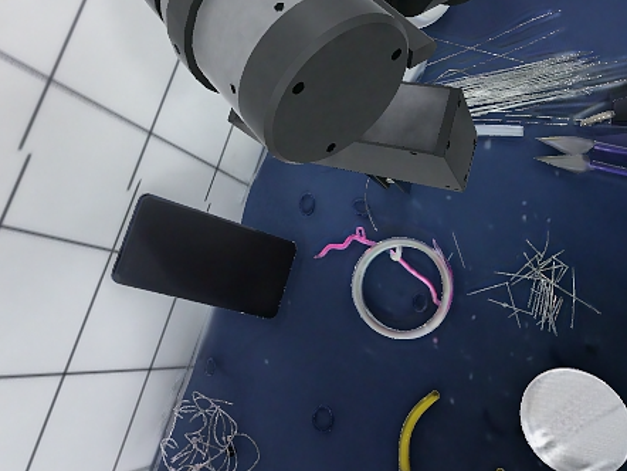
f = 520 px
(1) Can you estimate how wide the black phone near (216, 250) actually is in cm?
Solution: 7.8
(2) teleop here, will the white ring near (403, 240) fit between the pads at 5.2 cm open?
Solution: No.
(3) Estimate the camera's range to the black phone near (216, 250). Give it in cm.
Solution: 47.4
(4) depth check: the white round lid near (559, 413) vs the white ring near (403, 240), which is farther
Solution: white ring
